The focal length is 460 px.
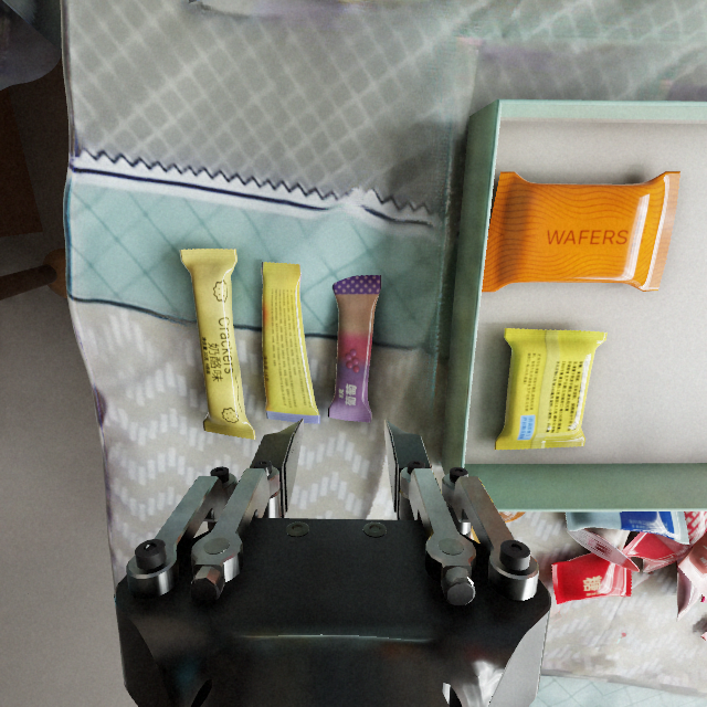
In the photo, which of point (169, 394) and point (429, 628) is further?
point (169, 394)

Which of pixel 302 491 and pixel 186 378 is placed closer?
pixel 186 378

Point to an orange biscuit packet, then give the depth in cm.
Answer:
(635,221), 25.4 cm

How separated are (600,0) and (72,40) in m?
0.28

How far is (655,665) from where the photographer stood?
0.40 m

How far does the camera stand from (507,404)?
0.30 m

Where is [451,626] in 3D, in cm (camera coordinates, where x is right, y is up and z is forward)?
(1.9, -5.3, 9.0)

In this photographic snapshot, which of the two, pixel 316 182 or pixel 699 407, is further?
pixel 699 407

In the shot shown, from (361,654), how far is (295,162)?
247mm

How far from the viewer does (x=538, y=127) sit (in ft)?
0.84

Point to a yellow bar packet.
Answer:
(282,363)

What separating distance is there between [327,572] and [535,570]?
44mm

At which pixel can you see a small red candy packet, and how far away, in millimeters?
(592, 573), 348 millimeters

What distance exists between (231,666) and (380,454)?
0.26m

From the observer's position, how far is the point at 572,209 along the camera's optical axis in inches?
9.88

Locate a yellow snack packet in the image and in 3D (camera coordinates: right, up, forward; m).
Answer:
(554, 399), at (0.126, -0.029, 0.291)

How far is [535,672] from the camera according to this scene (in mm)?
97

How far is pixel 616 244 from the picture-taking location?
0.848ft

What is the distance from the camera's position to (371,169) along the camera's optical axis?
257 mm

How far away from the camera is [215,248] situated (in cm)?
28.4

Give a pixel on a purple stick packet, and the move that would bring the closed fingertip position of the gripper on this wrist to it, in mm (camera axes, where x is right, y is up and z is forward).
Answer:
[351,391], offset (3, 8, 84)

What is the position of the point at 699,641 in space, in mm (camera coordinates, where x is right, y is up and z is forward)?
(293, -244, 392)
